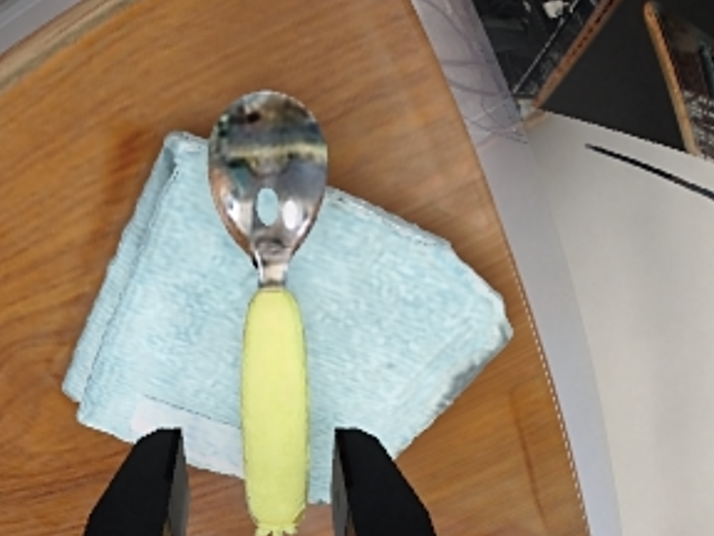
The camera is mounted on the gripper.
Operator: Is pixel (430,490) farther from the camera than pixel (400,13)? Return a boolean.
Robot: true
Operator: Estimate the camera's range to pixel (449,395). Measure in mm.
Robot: approx. 191 mm
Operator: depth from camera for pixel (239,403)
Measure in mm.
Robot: approx. 180 mm
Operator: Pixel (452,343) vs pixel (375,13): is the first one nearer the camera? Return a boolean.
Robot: false
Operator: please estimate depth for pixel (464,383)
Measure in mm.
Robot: approx. 190 mm
